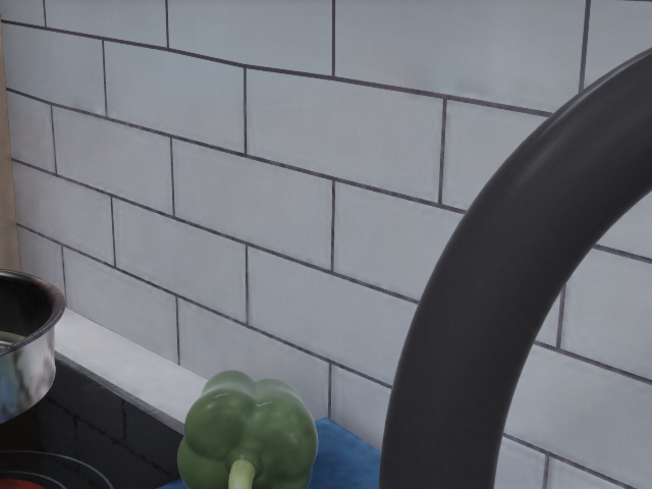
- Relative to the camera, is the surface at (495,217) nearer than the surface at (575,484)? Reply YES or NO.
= YES.
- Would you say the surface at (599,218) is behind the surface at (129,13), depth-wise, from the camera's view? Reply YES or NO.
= NO.
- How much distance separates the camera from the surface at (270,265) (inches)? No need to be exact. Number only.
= 16
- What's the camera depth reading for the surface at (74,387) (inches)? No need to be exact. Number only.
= 17
